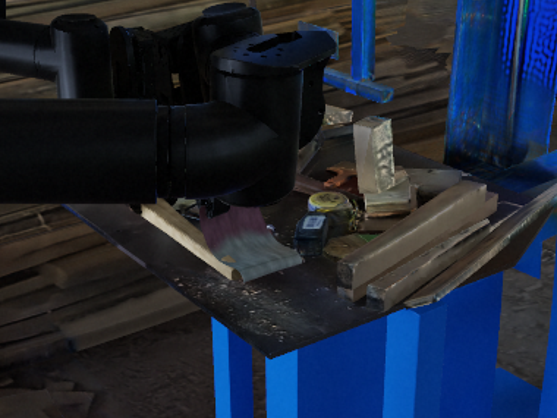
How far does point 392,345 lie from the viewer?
60.82 inches

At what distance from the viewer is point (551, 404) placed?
212.3 centimetres

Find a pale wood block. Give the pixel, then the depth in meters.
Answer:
(375, 179), 1.538 meters

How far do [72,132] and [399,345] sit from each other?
0.906 meters

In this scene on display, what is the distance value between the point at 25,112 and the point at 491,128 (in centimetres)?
141.5

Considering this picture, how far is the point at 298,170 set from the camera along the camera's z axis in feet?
5.668

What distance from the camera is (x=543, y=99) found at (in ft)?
6.163

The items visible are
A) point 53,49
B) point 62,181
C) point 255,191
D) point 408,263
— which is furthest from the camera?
point 408,263

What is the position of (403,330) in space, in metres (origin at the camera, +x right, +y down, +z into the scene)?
(0.194, 0.189, 1.512)

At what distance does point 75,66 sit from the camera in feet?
4.136

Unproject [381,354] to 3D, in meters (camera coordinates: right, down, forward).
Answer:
(0.204, 0.288, 1.929)

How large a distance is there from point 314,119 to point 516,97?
3.687 ft

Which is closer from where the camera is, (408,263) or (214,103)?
(214,103)

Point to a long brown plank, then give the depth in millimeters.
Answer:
(436,286), 1293 millimeters

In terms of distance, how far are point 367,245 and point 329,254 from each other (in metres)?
0.119

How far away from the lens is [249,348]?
2.027 meters

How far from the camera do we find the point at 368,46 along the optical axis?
4.715 ft

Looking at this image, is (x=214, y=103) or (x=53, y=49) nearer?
(x=214, y=103)

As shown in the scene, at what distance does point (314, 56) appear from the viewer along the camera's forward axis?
81.3 centimetres
